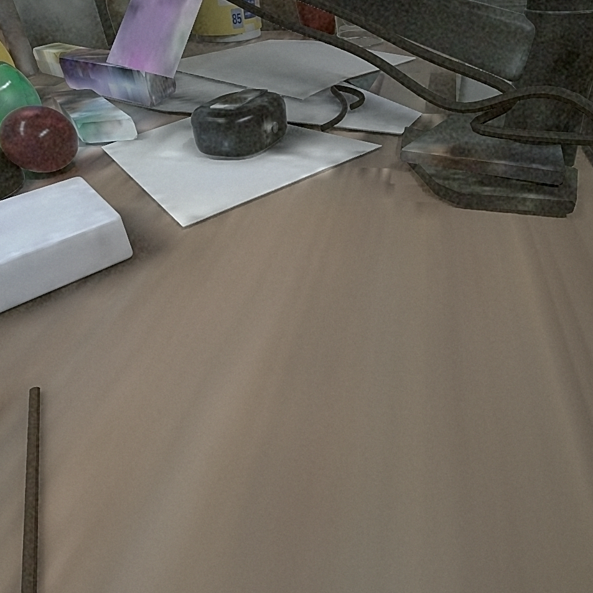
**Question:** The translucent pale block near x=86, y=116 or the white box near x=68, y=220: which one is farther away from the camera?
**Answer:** Looks like the translucent pale block.

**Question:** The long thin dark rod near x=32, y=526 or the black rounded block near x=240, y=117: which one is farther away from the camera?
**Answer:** Looks like the black rounded block.

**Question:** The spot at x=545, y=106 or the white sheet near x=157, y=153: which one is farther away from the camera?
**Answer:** Looks like the white sheet near x=157, y=153.

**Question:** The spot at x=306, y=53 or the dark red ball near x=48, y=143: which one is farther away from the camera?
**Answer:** Looks like the spot at x=306, y=53.

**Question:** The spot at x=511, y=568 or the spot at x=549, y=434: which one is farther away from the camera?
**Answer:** Looks like the spot at x=549, y=434.

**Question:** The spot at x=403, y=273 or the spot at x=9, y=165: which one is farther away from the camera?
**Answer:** Looks like the spot at x=9, y=165.

